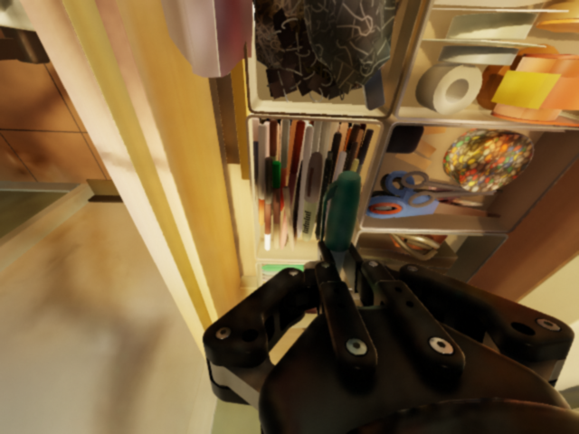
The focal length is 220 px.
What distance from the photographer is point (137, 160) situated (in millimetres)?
153

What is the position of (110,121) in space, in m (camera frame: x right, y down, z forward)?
(-0.108, -0.057, 0.130)

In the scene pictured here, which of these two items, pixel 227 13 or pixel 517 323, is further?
pixel 227 13

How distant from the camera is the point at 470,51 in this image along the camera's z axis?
19.2 cm

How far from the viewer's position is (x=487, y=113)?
260 millimetres

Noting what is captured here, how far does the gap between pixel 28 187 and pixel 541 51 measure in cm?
176.6

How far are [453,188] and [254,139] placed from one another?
0.283 metres

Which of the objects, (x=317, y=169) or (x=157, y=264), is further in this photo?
(x=317, y=169)

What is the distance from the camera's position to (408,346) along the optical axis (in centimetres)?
7.2

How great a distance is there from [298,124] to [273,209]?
0.118 meters

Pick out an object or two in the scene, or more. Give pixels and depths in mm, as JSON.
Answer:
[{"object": "large scissors", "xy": [380, 202], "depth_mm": 314}, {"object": "little scissors", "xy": [455, 190], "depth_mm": 310}, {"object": "tape roll", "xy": [441, 89], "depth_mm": 222}, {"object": "translucent flat sheet", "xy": [499, 28], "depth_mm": 177}]

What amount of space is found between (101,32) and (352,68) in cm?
17.2

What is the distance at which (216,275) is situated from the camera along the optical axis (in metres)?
0.305

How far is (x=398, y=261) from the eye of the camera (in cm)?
39.0

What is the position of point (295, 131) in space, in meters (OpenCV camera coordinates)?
(0.007, -0.096, 0.243)

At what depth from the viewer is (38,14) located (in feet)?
0.332

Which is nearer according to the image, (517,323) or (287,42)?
(517,323)

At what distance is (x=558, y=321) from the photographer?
0.077 m
